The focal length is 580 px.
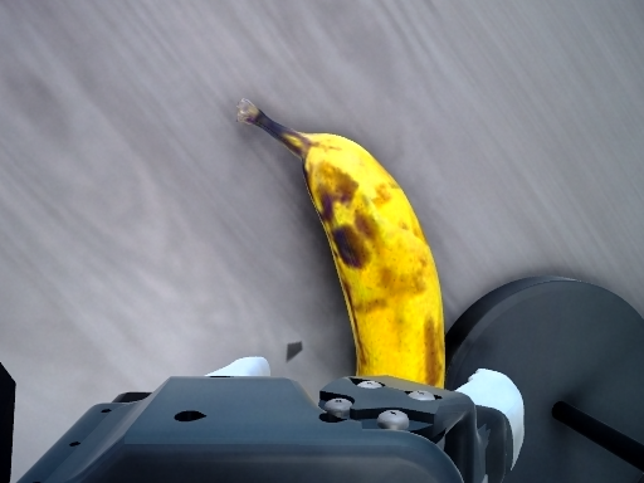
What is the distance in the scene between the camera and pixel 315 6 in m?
0.236

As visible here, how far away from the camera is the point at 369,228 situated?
0.700 ft

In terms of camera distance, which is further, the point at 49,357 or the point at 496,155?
the point at 496,155

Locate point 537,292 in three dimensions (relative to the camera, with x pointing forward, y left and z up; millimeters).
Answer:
(250, -93, -22)

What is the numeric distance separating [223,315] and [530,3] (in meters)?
0.192

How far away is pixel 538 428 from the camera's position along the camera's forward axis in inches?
10.03

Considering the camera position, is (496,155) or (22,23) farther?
(496,155)

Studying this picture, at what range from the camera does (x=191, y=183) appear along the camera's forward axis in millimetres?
230

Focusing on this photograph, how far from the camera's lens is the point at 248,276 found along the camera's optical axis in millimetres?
238

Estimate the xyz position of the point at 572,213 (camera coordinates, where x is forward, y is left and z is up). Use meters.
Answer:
(0.271, -0.118, 0.013)

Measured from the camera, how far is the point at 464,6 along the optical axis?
0.251 metres

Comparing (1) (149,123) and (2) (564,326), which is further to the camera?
(2) (564,326)

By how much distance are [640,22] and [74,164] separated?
10.23 inches

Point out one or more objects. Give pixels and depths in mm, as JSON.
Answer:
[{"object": "yellow banana", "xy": [365, 228], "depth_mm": 214}]

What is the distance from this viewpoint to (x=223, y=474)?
7.8 centimetres

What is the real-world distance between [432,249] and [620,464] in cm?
13.4

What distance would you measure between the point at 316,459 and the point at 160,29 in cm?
19.4

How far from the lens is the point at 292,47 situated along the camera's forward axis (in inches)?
9.27
